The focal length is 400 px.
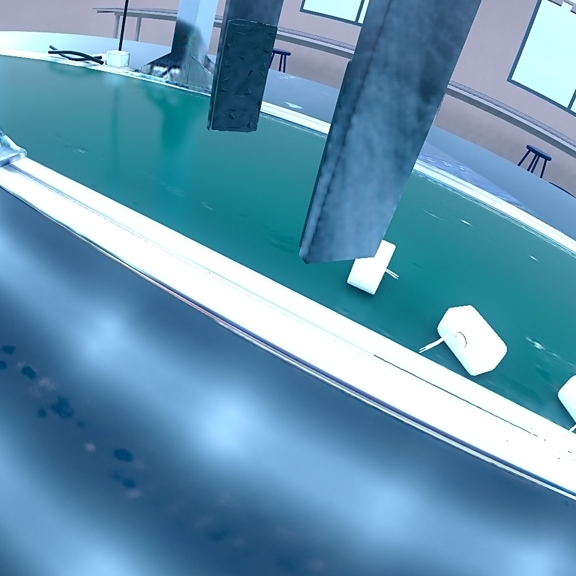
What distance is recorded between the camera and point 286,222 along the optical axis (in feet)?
0.94

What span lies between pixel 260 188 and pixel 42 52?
2.915 feet

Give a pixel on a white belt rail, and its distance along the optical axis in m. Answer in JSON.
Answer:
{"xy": [572, 479], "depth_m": 0.152}

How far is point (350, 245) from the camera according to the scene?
0.352 ft

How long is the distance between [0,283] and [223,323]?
12.8 centimetres

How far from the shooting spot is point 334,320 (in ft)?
0.69

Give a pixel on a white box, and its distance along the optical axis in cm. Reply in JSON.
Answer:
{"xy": [366, 275], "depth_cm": 23.2}

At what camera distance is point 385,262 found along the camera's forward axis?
233 millimetres

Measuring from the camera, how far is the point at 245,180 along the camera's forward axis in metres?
0.33

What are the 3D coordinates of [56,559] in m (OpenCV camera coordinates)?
(-0.077, 0.086, 0.094)

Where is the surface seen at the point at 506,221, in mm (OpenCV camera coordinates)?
(254, -81, 418)

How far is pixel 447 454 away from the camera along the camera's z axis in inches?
6.28

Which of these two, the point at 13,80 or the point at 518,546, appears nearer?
the point at 518,546

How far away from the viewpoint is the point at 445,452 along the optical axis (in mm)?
160

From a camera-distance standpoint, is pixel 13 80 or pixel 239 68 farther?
pixel 13 80

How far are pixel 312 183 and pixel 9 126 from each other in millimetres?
344

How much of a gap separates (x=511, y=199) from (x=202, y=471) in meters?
0.54

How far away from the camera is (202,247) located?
0.24 metres

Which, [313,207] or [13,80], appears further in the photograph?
[13,80]
